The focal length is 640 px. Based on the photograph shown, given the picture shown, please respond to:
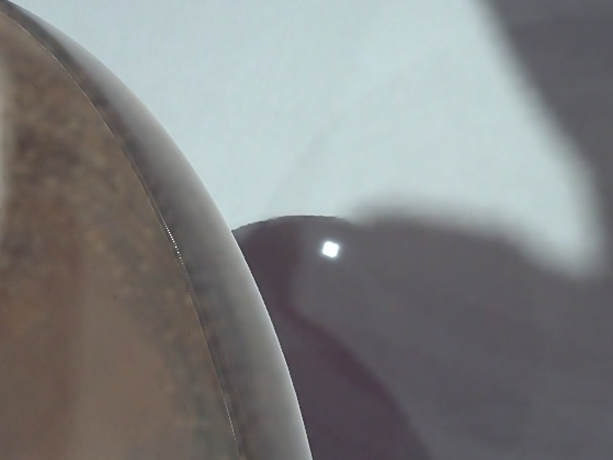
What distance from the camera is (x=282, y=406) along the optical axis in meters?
0.070

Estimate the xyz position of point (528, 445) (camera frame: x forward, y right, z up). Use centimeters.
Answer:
(16.3, 5.6, -5.4)

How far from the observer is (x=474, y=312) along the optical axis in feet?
0.560

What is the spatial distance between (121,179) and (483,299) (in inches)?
4.00

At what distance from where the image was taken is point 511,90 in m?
0.164

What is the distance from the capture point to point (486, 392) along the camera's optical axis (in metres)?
0.169

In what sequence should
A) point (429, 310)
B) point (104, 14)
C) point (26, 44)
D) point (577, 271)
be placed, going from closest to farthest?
point (26, 44) < point (577, 271) < point (429, 310) < point (104, 14)

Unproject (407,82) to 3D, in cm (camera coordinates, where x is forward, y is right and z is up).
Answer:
(18.2, 2.9, 4.2)

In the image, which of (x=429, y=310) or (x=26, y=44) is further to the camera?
(x=429, y=310)

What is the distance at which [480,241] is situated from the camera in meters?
0.169

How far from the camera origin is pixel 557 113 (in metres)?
0.158

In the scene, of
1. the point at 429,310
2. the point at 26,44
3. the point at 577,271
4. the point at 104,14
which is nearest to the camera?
the point at 26,44

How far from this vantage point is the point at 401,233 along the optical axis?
7.21 inches

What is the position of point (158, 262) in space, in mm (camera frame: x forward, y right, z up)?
(108, -25, -5)

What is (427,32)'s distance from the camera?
0.583 feet

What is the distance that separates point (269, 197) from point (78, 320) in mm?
96

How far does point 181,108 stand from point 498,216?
0.126 meters

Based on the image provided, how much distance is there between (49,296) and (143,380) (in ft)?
0.107

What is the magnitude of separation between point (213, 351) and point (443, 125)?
0.415 ft

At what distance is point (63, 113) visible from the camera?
118mm

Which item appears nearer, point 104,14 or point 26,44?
point 26,44

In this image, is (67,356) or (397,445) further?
(397,445)

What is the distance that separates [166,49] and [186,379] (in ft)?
0.547
